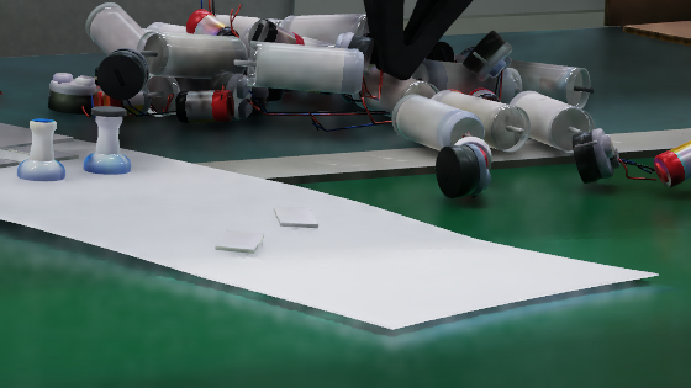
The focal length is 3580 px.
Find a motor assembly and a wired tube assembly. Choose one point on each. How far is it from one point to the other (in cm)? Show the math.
Motor assembly: at (460, 137), depth ≈ 156.1 cm
Wired tube assembly: at (327, 62), depth ≈ 160.5 cm
Difference in the image plane ≈ 6.6 cm
Depth difference = 160.5 - 156.1 = 4.4 cm
Total distance = √(difference in the image plane² + depth difference²) = √(6.6² + 4.4²) = 7.9 cm
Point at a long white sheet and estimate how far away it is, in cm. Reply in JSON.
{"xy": [112, 210], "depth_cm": 140.2}
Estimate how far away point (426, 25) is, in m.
1.667
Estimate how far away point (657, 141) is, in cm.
164.0
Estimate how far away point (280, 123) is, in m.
1.647
